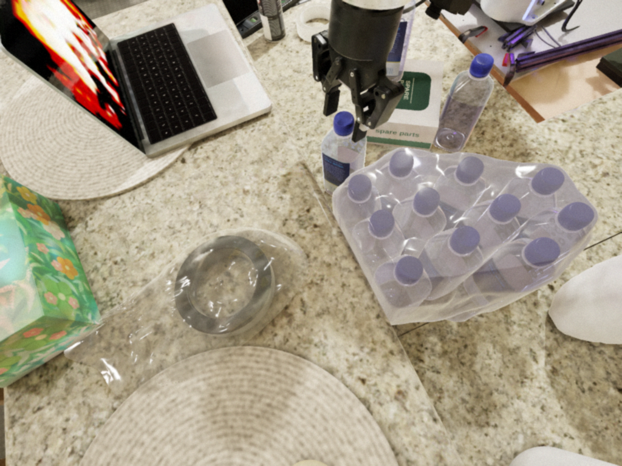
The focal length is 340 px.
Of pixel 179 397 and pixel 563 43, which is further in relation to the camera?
pixel 563 43

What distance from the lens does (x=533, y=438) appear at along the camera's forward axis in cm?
45.9

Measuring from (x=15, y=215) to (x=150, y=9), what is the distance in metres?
0.54

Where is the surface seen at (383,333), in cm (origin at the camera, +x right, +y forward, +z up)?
(8.9, 41.8, -12.3)

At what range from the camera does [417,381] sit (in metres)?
0.40

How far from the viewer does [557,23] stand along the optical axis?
914 mm

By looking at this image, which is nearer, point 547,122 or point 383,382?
point 383,382

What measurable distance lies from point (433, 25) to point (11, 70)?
902mm

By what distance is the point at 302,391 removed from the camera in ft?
1.29

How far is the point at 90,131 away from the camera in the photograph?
585 millimetres

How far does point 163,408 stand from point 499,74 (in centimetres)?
101.1

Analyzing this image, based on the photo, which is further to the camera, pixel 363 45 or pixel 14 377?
pixel 14 377

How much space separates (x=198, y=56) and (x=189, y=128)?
0.17 m

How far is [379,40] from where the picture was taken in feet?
1.15

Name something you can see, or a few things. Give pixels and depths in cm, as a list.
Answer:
- silver laptop (181, 82): 60.3 cm
- dark gray ring (220, 283): 42.4 cm
- water bottle (461, 124): 58.2 cm

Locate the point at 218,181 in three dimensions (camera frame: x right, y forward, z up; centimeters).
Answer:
(-14.2, 53.0, 8.0)

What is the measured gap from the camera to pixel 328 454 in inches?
14.40

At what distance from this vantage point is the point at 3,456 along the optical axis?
1.28 m
